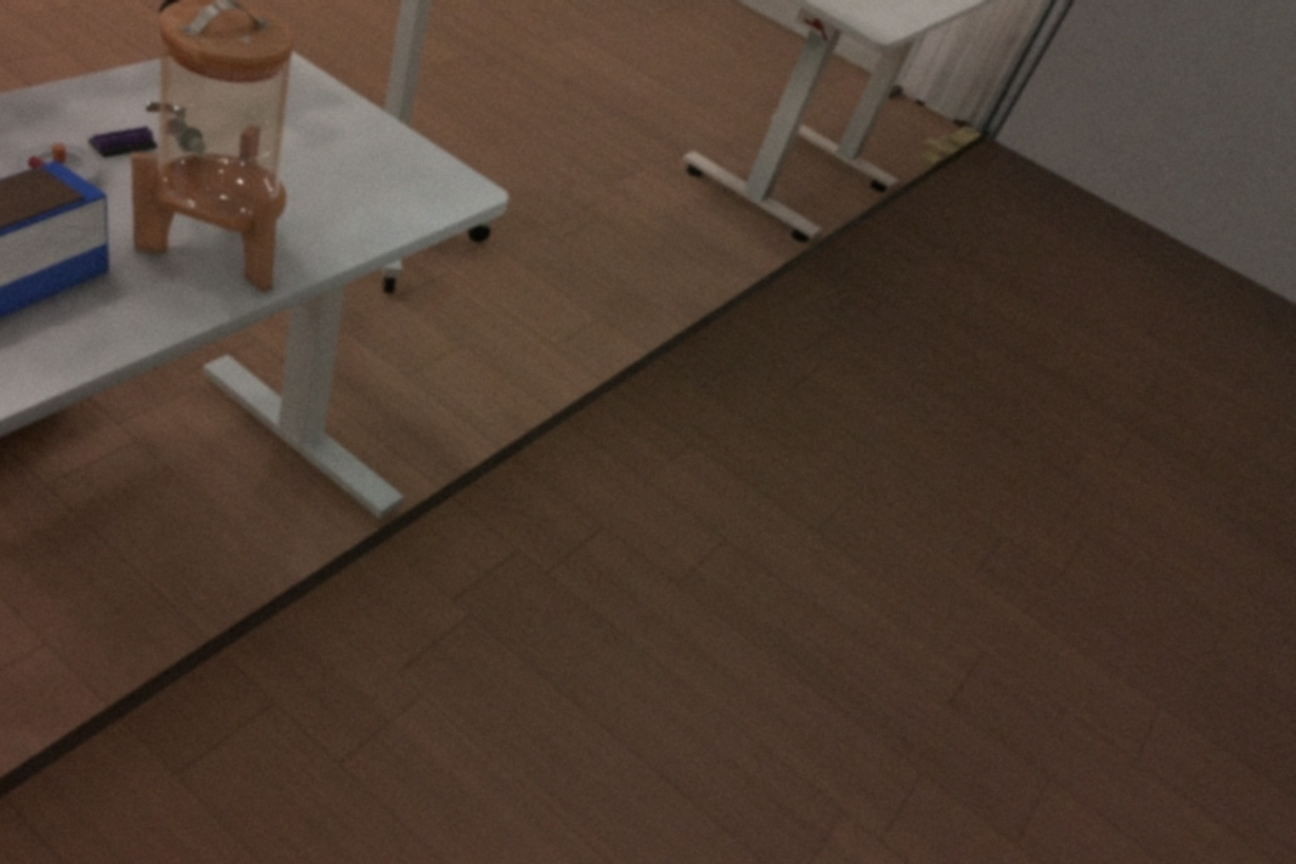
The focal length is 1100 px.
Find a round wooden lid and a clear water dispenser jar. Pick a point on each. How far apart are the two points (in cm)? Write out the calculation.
Round wooden lid: at (222, 39), depth ~ 126.6 cm
Clear water dispenser jar: at (234, 128), depth ~ 130.5 cm
Gap across the image ~ 9.1 cm
Depth gap = 130.5 - 126.6 = 3.9 cm
Total distance = sqrt(gap across the image**2 + depth gap**2) = sqrt(9.1**2 + 3.9**2) = 9.9 cm
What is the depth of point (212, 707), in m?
1.835
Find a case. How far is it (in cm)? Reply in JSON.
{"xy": [76, 234], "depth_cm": 133.4}
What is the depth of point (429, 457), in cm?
238.4
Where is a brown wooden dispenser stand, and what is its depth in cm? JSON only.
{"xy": [148, 197], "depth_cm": 140.7}
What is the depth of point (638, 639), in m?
2.170
